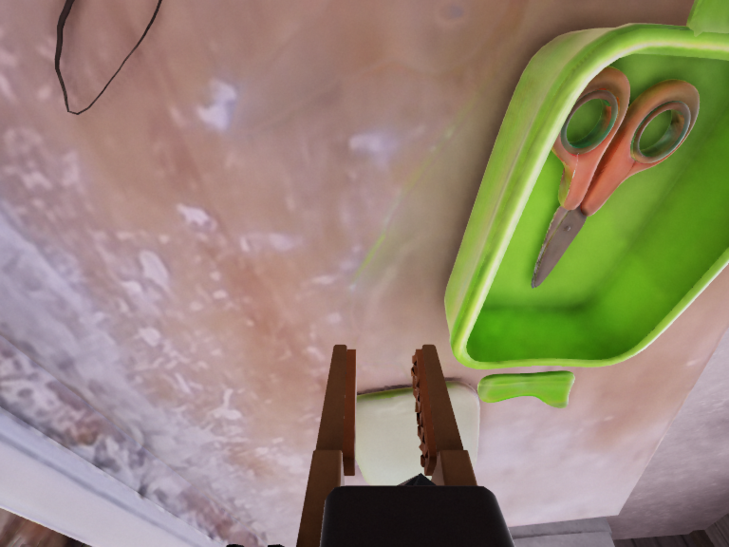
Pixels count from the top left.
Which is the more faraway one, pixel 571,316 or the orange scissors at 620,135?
Pixel 571,316.
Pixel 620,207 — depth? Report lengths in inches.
8.1 in.
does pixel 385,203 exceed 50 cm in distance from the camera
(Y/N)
N.
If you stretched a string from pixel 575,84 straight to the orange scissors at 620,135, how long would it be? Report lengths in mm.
66 mm.
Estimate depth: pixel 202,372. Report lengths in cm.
28.6 cm.
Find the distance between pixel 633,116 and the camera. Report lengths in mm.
166 mm.
